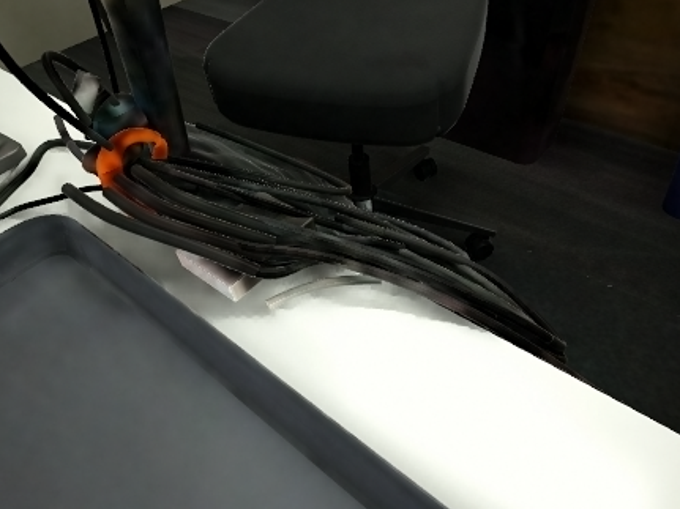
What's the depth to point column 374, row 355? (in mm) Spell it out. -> two hundred thirty-four millimetres
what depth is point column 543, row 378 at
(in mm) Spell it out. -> two hundred sixteen millimetres
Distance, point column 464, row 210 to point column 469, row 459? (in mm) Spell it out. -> one thousand two hundred seventy-nine millimetres
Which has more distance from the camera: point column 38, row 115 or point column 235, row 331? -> point column 38, row 115
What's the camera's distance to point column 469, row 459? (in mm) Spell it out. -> one hundred ninety-six millimetres
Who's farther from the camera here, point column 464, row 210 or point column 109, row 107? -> point column 464, row 210
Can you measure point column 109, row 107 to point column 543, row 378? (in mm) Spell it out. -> two hundred sixty-two millimetres
